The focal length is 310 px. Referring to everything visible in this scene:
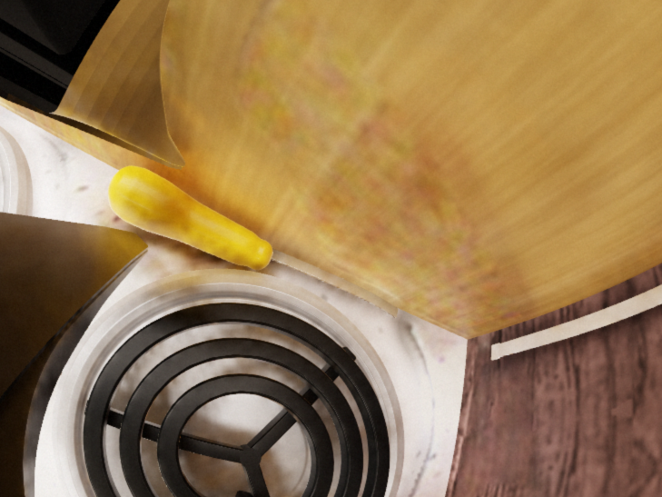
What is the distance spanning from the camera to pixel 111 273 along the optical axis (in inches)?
2.56

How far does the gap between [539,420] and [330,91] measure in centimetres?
14.6

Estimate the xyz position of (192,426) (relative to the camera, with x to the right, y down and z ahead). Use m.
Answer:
(-0.046, 0.059, 0.086)

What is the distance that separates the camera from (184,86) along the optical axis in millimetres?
75

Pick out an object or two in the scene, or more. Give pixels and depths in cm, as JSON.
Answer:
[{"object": "yellow toy food", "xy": [138, 207], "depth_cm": 9.6}, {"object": "thin flat strip", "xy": [277, 255], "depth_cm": 13.2}]

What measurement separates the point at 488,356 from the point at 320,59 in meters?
0.16

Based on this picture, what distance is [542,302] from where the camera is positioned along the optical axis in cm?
11.8

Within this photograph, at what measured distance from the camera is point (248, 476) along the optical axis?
0.08 m

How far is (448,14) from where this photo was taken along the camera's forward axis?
0.154ft

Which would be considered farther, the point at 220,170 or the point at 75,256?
the point at 220,170

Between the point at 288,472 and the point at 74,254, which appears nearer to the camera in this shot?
the point at 74,254

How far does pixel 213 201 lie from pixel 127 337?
0.201 ft

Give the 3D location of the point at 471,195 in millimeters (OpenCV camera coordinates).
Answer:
(41, -15, 84)

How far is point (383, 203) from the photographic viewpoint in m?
0.10

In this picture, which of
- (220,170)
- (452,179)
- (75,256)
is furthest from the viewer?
(220,170)

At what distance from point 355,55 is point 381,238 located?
0.07 meters

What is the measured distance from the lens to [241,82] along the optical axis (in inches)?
2.82

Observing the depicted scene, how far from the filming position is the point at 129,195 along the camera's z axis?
9.4 cm
